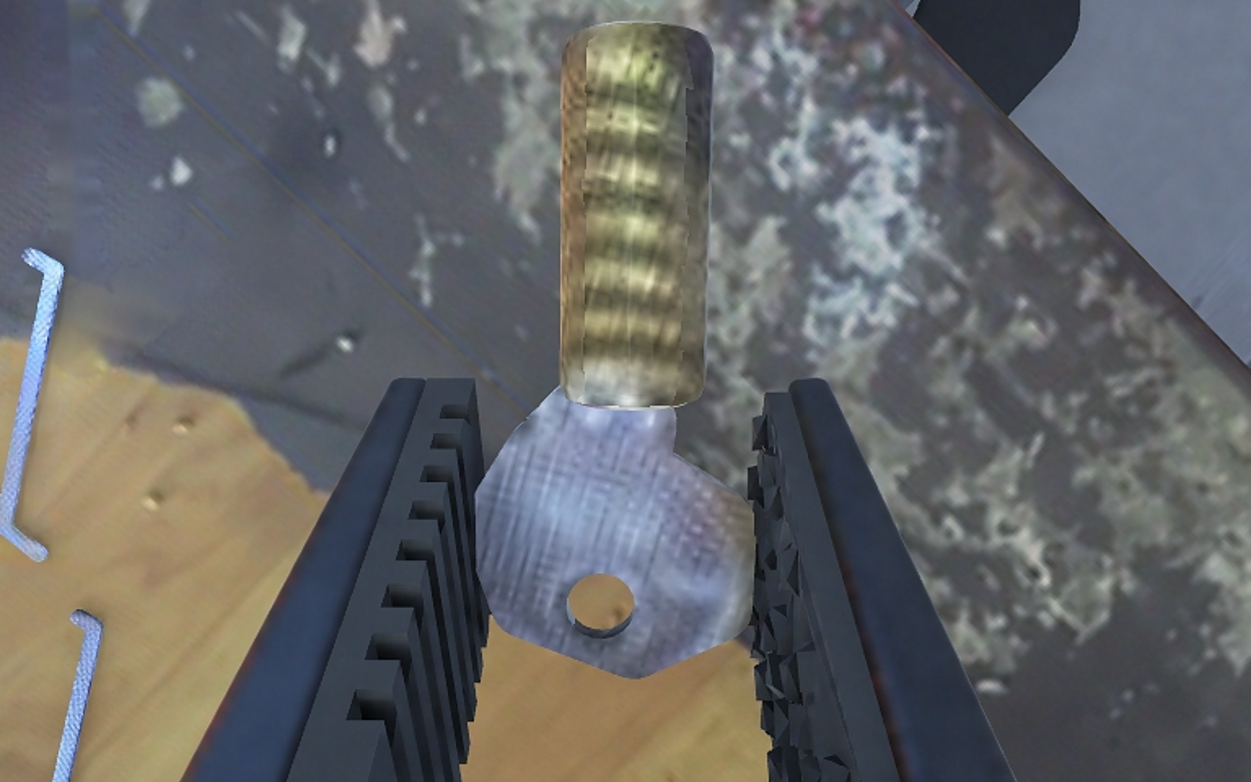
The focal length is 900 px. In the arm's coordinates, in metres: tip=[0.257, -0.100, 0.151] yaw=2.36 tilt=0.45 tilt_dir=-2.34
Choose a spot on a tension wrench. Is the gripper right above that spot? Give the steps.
Tension wrench: at (39, 334)
Where the gripper would land: (625, 356)
Error right in the picture ≈ -0.145 m
Error up in the picture ≈ 0.006 m
Picture right, in the arm's axes = (cos(yaw), sin(yaw)) = (cos(2.36), sin(2.36)) = (-0.710, 0.704)
Picture up, in the arm's axes = (-sin(yaw), cos(yaw)) = (-0.704, -0.710)
Move = error right · picture right + error up · picture up = -0.145 · (-0.710, 0.704) + 0.006 · (-0.704, -0.710) = (0.099, -0.106) m
Goal = tip + move = (0.257, -0.100) + (0.099, -0.106) = (0.356, -0.206) m
Distance to move = √(0.099² + (-0.106)²) = 0.145 m
Lined up (within 0.02 m)? 0.145 ≥ 0.02, so no
